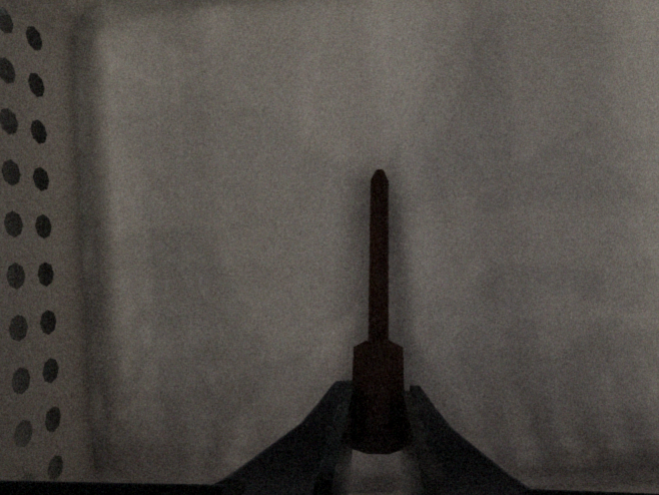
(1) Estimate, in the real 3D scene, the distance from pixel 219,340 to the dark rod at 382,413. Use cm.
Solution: A straight line from pixel 219,340 to the dark rod at 382,413 would be 8.7 cm long.
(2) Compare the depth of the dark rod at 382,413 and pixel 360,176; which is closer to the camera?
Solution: For the dark rod at 382,413 versus pixel 360,176, closer to the camera is the dark rod at 382,413.
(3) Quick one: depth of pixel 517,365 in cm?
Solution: The depth of pixel 517,365 is 18.4 cm.
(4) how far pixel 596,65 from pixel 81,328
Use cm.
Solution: The 3D distance between pixel 596,65 and pixel 81,328 comes to 21.3 cm.
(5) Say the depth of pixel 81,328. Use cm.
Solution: Relative to the camera, pixel 81,328 sits at a depth of 19.9 cm.
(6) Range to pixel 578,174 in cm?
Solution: Measured from the camera, pixel 578,174 is 18.2 cm away.
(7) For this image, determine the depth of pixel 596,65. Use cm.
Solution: In this image, the depth of pixel 596,65 is roughly 18.2 cm.
